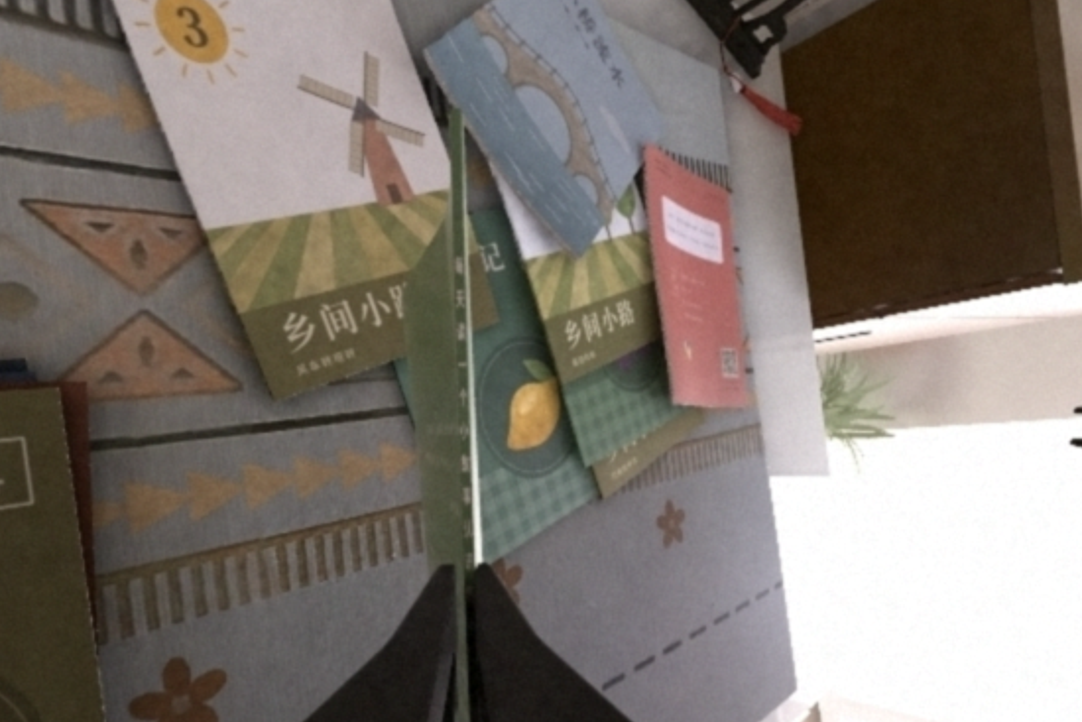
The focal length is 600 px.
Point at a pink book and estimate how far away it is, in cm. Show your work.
Position in the image: (705, 347)
Endpoints: (684, 167), (705, 405)
Size in the image = sqrt((705 - 684)**2 + (405 - 167)**2) = 239 px
Actual size ~ 22.5 cm
Distance = focal length * actual size / size in the image = 600 * 22.5 / 239 = 56.5 cm
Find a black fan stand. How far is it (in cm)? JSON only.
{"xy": [707, 2], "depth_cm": 61.6}
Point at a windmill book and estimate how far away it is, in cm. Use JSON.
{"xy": [335, 201], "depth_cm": 34.5}
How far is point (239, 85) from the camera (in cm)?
31.7
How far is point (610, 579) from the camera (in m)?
0.477
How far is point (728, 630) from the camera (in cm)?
57.6
